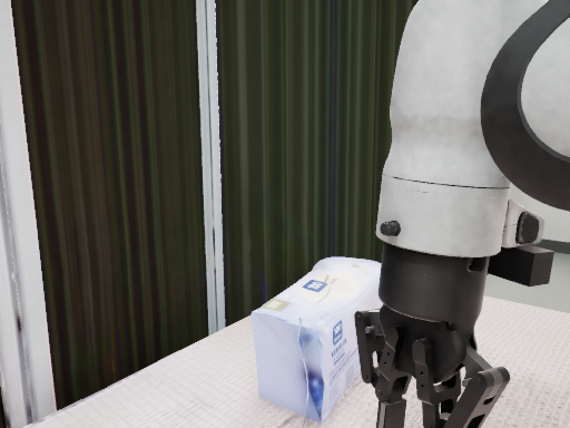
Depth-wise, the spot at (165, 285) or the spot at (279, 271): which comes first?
the spot at (165, 285)
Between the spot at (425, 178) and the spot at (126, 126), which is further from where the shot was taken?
the spot at (126, 126)
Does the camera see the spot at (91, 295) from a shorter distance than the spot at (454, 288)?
nope
